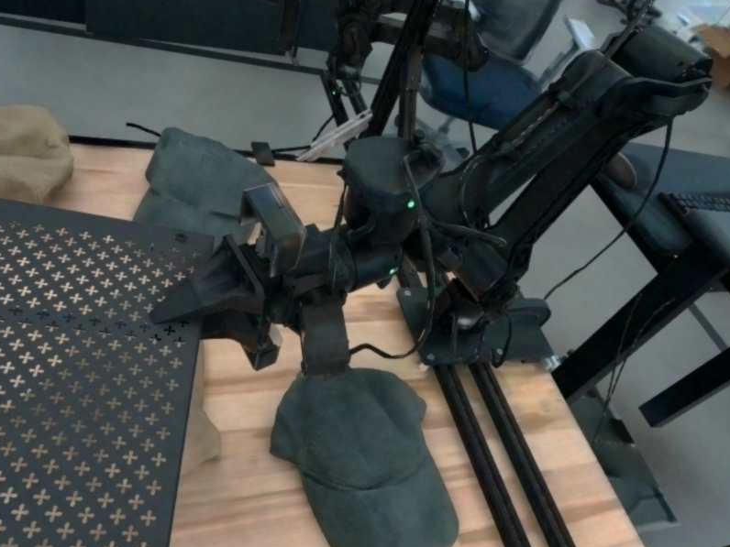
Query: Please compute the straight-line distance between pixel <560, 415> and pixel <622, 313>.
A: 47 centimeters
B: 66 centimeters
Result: A
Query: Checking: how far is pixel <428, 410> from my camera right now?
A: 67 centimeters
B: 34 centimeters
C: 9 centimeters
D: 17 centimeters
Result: A
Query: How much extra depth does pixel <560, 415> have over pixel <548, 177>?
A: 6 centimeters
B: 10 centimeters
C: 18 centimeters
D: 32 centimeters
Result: C
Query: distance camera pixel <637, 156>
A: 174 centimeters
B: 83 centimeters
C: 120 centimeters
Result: C
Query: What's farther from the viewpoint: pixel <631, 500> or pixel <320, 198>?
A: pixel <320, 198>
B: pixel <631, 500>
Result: B
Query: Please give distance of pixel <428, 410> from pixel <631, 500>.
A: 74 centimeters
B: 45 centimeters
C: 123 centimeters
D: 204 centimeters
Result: C
